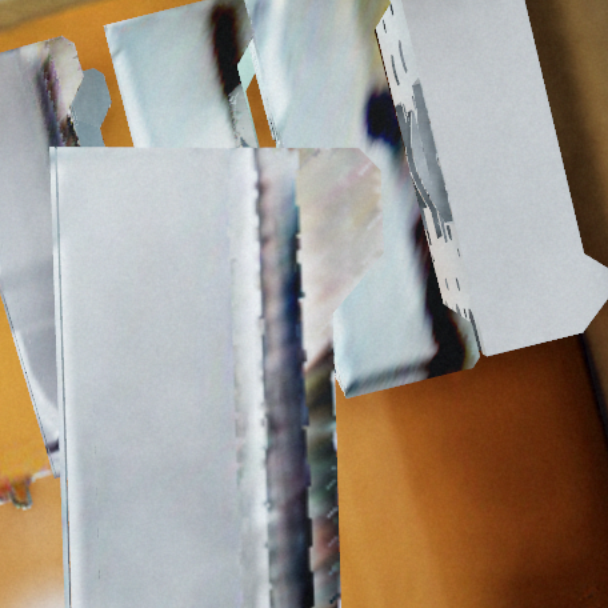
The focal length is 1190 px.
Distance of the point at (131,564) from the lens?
~0.158 m.
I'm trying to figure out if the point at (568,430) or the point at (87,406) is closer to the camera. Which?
The point at (87,406).
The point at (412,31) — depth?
~0.370 m.
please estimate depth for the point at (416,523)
~0.453 m.
